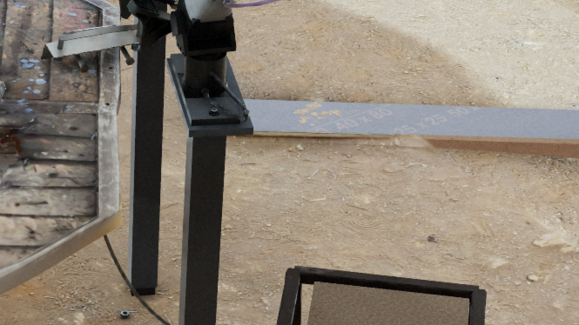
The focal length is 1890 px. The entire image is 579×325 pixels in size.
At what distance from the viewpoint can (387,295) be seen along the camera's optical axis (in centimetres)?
299.5

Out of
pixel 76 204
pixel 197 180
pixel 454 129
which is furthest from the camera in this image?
pixel 454 129

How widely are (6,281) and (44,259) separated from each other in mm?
69

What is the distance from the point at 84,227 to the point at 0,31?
0.591 meters

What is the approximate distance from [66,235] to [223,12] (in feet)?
1.459

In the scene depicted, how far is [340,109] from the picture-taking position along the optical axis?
4.441 m

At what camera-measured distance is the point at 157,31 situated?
2968mm

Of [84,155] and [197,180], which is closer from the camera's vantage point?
[84,155]

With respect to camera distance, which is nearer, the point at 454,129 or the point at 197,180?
the point at 197,180

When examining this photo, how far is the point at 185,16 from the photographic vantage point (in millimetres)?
2829

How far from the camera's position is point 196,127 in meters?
2.801

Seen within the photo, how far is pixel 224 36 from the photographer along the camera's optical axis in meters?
2.857

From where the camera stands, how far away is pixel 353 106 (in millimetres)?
4455

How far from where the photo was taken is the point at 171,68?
2.953 meters

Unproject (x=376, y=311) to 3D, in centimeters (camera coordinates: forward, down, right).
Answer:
(295.7, 23.4, 13.6)

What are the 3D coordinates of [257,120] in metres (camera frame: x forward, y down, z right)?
(4.396, -0.098, -0.075)

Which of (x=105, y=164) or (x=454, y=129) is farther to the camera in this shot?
(x=454, y=129)

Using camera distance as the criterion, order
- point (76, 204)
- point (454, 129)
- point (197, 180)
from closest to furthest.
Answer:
1. point (76, 204)
2. point (197, 180)
3. point (454, 129)

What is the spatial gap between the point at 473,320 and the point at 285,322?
29.7cm

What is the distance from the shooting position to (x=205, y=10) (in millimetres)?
2782

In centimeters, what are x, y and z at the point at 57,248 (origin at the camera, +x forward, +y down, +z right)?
(254.9, 11.6, -31.0)

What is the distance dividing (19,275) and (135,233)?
3.893 ft

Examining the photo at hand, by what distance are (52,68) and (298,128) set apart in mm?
1450
